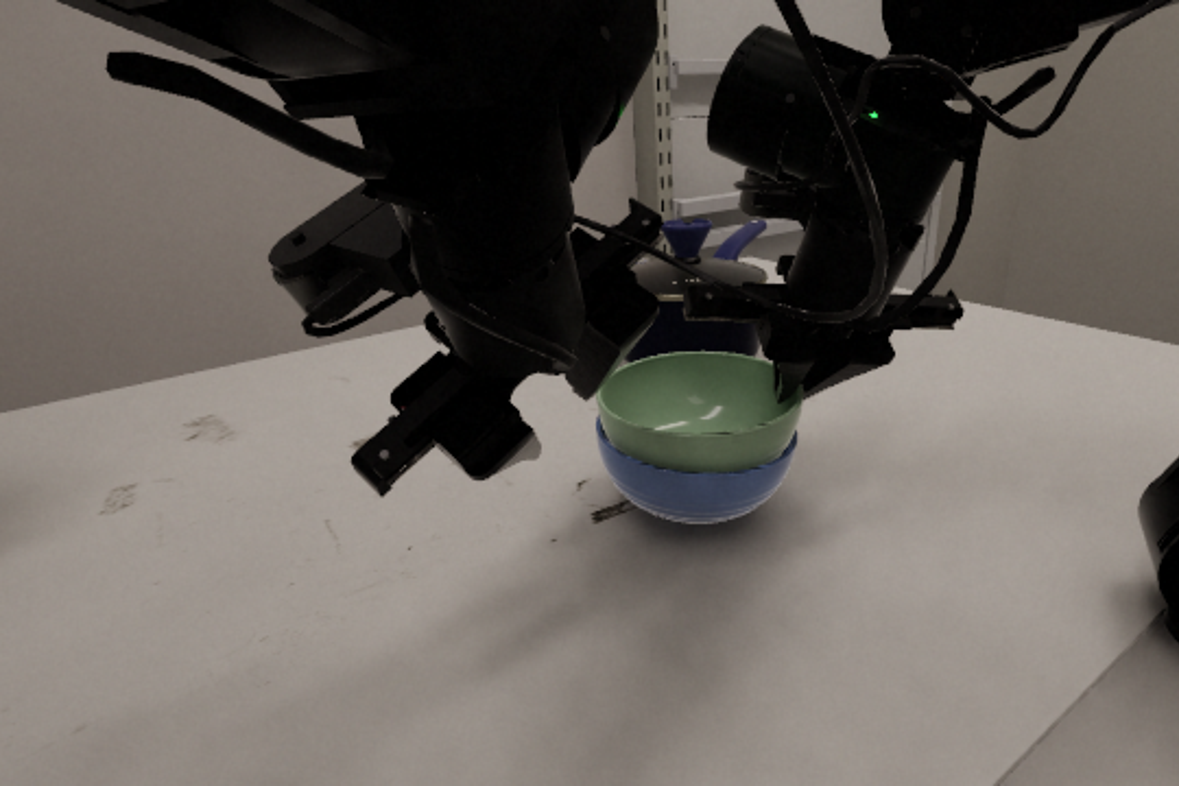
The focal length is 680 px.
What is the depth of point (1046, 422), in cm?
56.7
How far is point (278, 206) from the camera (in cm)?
116.8
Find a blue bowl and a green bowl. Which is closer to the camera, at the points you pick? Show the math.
Blue bowl: at (704, 498), depth ≈ 40.3 cm
Green bowl: at (638, 418), depth ≈ 48.9 cm
Compare the depths: 40.3 < 48.9
Answer: blue bowl
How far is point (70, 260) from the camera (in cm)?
103.2
